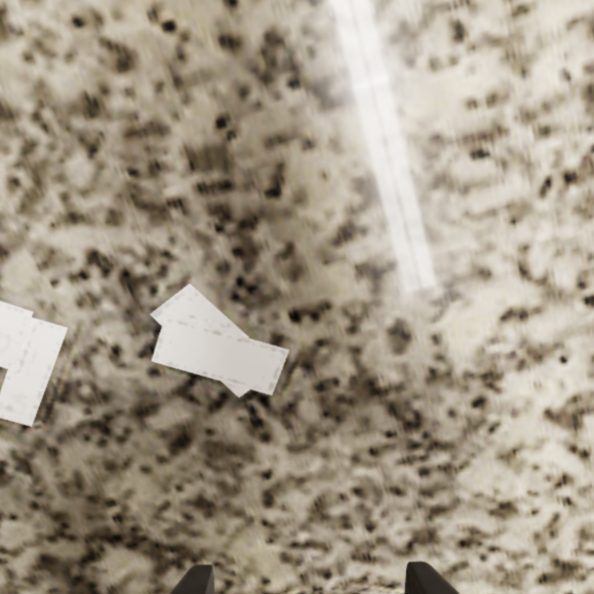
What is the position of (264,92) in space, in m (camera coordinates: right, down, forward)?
(-0.006, -0.037, 0.126)

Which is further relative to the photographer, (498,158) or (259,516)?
(259,516)

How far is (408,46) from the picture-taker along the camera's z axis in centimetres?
12.3

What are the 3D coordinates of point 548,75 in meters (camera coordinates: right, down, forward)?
(0.045, -0.040, 0.125)

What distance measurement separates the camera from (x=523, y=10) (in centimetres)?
12.1

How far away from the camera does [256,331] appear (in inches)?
5.60

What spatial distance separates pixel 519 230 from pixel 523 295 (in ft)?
0.045

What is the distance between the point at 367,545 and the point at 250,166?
0.091 metres

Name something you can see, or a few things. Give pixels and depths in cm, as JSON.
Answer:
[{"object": "white paper scrap", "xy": [255, 373], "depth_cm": 14.3}]

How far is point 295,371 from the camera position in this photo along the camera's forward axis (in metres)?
0.145

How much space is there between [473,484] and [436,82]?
0.088 meters

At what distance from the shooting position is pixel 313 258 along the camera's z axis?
5.39 inches

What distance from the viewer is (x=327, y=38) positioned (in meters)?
0.122

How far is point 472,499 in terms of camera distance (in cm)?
15.7

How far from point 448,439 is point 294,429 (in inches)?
1.33

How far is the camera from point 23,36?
122 mm

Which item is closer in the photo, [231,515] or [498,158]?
[498,158]
